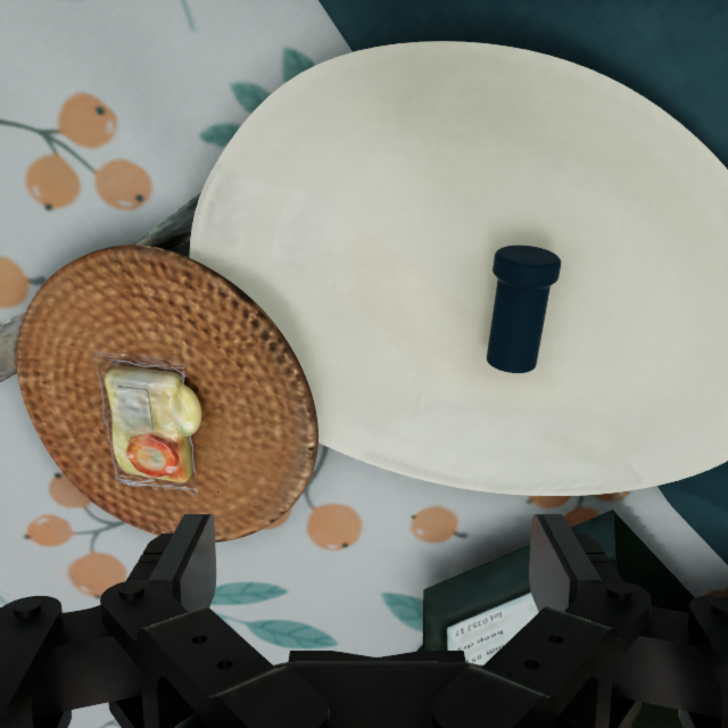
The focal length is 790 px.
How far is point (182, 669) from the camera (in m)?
0.12
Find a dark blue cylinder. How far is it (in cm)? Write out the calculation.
Pixel: (535, 273)
Opposite edges: (517, 372), (528, 245)
Size in pixels = √((528 − 517)² + (372 − 245)²) = 127 px
Physical size ≈ 5.3 cm
Depth = focal length × physical size / size in pixels = 790 × 5.3 / 127 = 33.0 cm
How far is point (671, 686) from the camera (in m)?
0.15
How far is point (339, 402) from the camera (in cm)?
34.9
